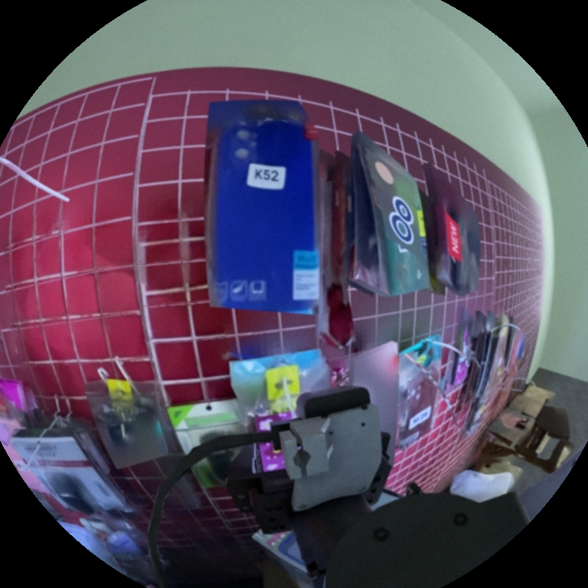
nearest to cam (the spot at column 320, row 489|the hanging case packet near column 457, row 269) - the spot at column 320, row 489
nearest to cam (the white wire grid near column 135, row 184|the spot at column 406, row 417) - the white wire grid near column 135, row 184
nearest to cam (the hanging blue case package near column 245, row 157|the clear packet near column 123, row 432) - the hanging blue case package
